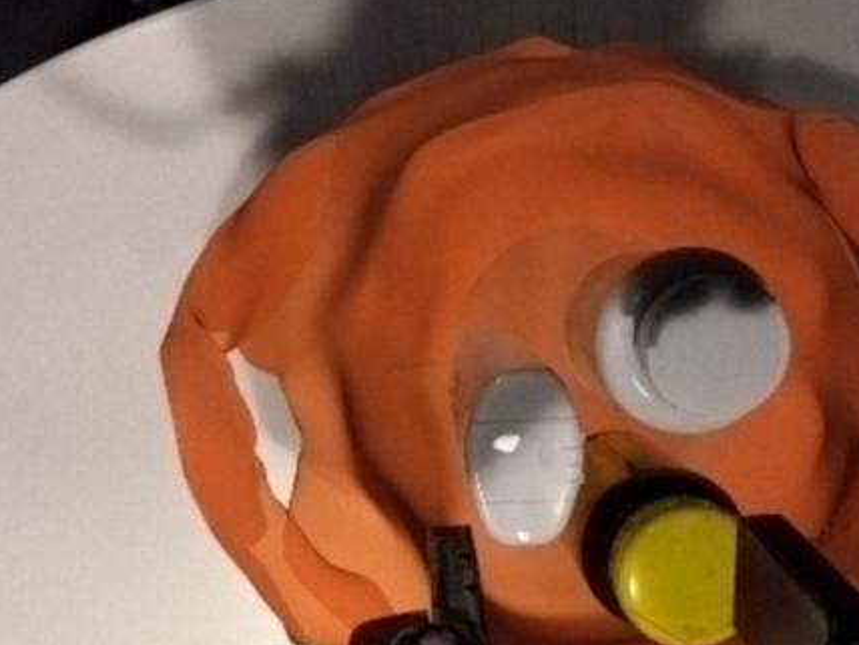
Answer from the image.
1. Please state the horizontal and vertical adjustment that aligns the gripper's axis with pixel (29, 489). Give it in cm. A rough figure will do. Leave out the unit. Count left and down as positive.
(17, 6)
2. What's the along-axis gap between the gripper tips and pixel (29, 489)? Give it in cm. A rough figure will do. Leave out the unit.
20
